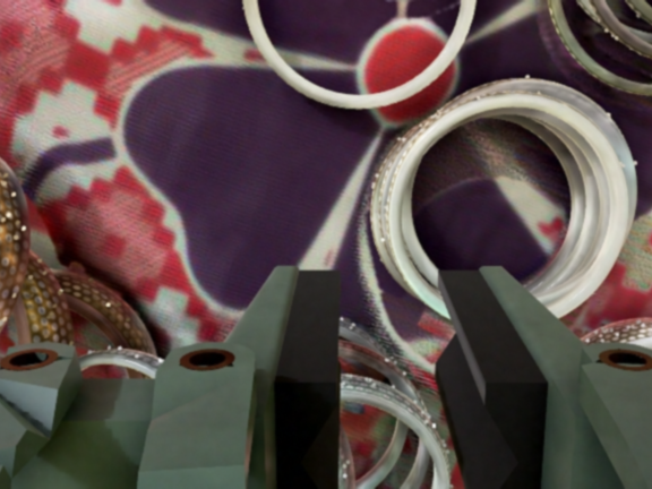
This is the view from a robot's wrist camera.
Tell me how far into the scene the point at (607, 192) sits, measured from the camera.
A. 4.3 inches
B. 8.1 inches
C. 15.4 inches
B
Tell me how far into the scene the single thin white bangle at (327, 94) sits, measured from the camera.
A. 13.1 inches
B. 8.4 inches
B
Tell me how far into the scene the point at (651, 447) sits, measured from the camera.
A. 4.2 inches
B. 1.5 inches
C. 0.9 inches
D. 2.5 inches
D
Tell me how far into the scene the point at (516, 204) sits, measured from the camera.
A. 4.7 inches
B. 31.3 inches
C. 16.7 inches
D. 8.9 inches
D
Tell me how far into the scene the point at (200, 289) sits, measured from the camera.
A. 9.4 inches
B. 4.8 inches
A
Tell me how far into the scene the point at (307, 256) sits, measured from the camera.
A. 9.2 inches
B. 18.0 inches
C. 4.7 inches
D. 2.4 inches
A
